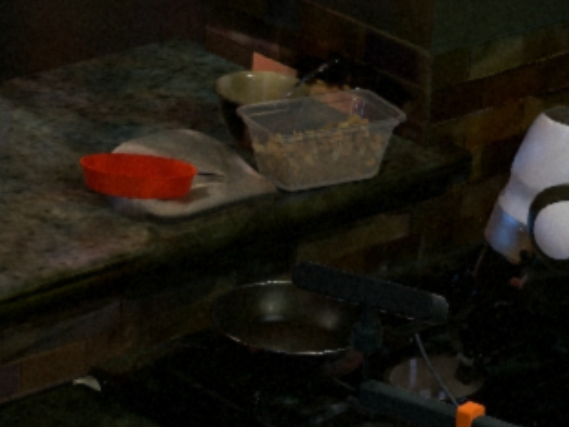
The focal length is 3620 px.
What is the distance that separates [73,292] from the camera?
4.26 m

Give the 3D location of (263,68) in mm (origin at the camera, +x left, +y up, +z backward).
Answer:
(28, 195, -4878)

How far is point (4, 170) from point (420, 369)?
0.64m

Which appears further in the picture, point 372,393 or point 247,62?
point 247,62

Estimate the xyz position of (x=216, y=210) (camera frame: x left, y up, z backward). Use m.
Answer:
(0.084, 0.003, -4.435)

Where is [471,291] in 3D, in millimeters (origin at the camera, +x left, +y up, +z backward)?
(-242, -100, -4694)

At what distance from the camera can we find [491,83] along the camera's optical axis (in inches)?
185.89

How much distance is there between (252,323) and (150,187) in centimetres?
20.7

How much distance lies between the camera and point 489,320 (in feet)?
13.62

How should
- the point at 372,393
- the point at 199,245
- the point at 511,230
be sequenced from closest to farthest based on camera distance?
1. the point at 372,393
2. the point at 511,230
3. the point at 199,245

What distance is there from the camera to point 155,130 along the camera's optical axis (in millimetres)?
4678

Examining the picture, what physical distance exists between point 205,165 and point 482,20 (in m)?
0.42

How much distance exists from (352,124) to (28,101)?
0.45 m

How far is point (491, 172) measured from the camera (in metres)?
4.78

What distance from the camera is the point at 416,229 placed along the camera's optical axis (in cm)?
471.3

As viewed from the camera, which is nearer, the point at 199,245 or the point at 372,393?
the point at 372,393

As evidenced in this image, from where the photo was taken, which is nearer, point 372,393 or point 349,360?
point 372,393

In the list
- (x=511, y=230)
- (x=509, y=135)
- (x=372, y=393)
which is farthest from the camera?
(x=509, y=135)

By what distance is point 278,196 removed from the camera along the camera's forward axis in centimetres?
449.9

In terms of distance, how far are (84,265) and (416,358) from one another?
409 mm

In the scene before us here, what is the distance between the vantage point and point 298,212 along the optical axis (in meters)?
4.48

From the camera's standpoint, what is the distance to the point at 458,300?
4.53 m

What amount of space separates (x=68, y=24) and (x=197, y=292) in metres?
0.83
